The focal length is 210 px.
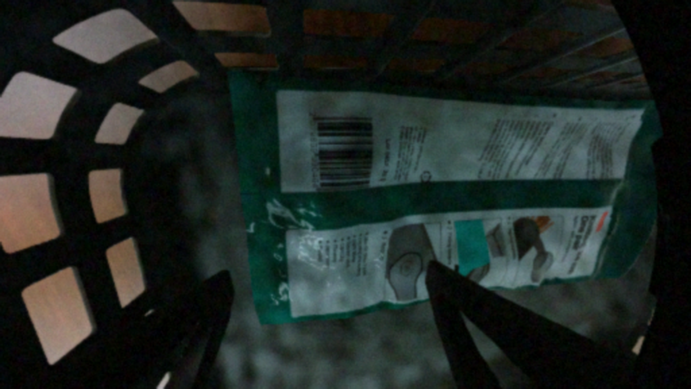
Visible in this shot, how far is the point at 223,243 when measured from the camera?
11.8 centimetres

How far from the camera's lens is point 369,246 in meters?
0.12

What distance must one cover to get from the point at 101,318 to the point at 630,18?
0.13 m

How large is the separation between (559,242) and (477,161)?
0.09 metres

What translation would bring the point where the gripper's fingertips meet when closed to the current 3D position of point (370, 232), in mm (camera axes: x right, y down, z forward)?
(20, -16, 21)

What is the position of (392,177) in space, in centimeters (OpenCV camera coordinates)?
(2.6, -0.9, 11.8)

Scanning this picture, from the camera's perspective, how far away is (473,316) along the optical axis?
0.07 m

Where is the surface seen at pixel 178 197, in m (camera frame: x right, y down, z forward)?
(-0.084, 0.002, 0.108)

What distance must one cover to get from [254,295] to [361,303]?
6.3cm

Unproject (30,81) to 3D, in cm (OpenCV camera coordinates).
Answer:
(-16.1, -5.7, 10.9)

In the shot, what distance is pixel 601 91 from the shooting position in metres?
0.14

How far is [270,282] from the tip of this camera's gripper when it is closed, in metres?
0.04

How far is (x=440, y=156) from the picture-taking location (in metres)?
0.13

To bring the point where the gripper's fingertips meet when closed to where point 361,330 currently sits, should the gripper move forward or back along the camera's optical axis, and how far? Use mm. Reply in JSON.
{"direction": "forward", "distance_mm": 49}

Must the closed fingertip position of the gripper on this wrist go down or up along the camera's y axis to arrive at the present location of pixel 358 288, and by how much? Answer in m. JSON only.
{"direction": "down", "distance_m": 0.018}

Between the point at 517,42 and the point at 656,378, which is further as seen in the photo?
the point at 517,42

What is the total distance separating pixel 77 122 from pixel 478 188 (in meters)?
0.19

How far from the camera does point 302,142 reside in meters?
0.10

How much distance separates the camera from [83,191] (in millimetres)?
71

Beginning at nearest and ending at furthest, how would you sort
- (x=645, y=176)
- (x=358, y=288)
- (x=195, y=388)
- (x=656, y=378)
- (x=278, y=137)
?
(x=656, y=378), (x=195, y=388), (x=278, y=137), (x=358, y=288), (x=645, y=176)

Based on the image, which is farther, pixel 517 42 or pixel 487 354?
pixel 487 354

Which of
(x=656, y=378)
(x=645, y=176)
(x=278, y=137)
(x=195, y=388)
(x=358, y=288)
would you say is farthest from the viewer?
(x=645, y=176)

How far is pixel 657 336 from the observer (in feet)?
0.03

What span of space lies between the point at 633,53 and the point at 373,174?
11.8 centimetres

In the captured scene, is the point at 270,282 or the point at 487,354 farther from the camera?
the point at 487,354

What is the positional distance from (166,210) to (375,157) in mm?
107

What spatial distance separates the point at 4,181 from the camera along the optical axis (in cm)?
11.5
